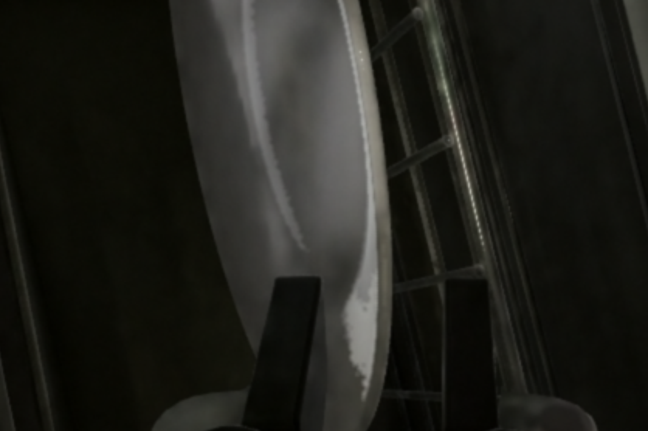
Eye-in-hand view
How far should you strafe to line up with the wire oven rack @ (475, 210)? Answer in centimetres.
1.6 cm to the right or so.
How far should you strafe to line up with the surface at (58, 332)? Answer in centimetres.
12.0 cm to the left or so.
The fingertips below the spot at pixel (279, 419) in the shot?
No.
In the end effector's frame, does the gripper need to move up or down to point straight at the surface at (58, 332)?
You'd move down.
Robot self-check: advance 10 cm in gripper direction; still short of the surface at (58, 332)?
yes
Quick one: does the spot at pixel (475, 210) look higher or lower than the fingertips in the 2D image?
In the 2D image, the spot at pixel (475, 210) appears higher than the fingertips.
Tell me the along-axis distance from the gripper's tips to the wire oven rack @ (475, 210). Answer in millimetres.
About 29 mm along the axis.
